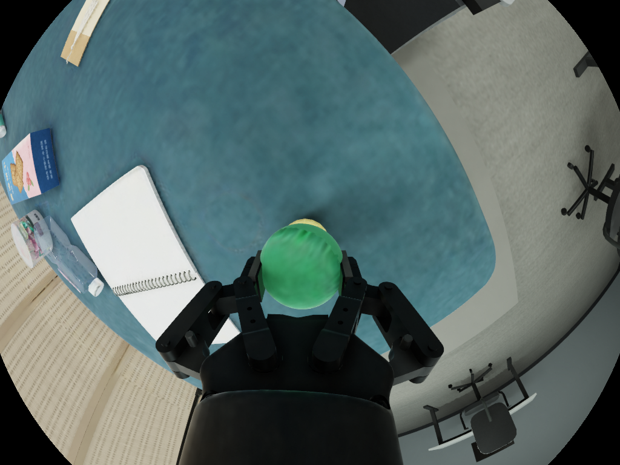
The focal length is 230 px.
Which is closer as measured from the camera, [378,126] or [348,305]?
[348,305]

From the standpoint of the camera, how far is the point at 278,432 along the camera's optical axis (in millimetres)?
38

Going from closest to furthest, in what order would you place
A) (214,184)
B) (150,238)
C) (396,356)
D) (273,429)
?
(273,429) < (396,356) < (214,184) < (150,238)

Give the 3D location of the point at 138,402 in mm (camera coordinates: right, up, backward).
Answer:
(-757, -749, -607)

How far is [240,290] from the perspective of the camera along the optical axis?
4.91 inches

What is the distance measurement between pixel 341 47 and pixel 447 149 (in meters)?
0.145

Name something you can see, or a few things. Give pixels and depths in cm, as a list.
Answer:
- green ball (305, 249): 14.2 cm
- clear plastic bottle (67, 253): 23.0 cm
- white spiral notebook (120, 224): 23.0 cm

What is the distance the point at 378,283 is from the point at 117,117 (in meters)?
0.379

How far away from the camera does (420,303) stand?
296mm

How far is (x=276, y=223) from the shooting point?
0.239 m

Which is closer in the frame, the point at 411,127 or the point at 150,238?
the point at 411,127

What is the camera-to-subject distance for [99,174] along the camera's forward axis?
0.205 metres

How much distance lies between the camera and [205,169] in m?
0.210

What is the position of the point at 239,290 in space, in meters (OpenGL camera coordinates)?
(-0.041, -0.034, -0.125)

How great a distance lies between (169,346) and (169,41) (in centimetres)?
26.5

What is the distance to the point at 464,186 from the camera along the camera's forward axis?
216 mm

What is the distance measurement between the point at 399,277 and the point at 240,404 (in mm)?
263

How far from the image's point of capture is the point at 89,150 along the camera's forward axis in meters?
0.188
